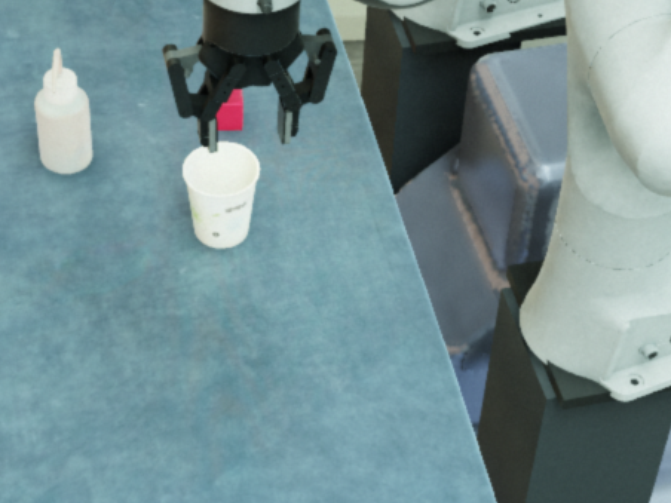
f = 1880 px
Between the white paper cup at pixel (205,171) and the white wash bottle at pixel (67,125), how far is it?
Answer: 14 cm.
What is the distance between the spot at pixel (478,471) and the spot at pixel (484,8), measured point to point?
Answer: 59 cm.
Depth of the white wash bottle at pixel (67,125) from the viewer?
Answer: 186 cm.
